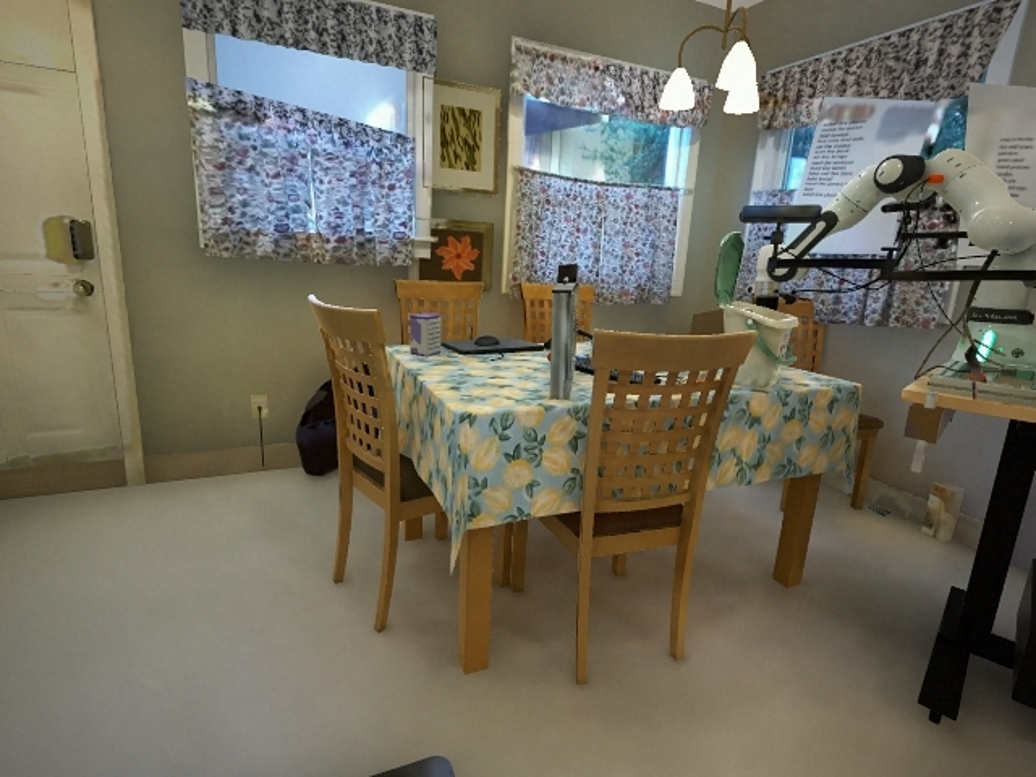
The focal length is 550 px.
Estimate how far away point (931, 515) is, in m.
2.36
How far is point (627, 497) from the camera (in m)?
1.41
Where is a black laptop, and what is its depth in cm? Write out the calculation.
Pixel: (460, 345)
Opposite edges: (446, 348), (537, 343)
Size in pixels = sqrt((537 - 446)^2 + (348 - 343)^2) = 91 px
Actual size: about 34.9 cm
Depth = focal length * actual size / size in pixels = 550 * 34.9 / 91 = 210.9 cm
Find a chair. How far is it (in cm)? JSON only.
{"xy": [390, 470], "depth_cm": 150.7}
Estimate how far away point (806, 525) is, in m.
1.90
